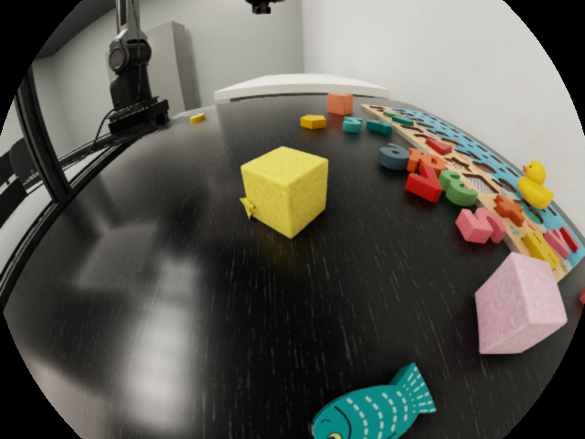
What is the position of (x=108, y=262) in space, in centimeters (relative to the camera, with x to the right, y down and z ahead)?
(-12.3, 2.8, 10.0)

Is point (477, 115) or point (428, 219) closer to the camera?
point (428, 219)

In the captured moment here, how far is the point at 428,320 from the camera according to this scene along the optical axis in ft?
0.233

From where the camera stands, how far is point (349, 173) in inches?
6.50

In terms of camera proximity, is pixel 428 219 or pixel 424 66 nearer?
pixel 428 219

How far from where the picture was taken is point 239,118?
1.096ft

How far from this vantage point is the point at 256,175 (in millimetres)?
100

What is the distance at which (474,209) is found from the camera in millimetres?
125

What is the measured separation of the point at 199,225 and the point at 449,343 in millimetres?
149

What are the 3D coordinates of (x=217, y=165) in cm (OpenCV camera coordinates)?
(-7.3, -5.2, 18.9)

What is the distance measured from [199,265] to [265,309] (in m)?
0.043

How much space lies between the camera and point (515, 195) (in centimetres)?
13.0

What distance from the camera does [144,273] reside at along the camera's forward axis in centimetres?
9.5

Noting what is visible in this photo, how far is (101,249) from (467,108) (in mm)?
637

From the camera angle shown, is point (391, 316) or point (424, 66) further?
point (424, 66)

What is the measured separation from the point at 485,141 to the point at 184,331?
0.541 meters

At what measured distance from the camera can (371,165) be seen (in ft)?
0.579

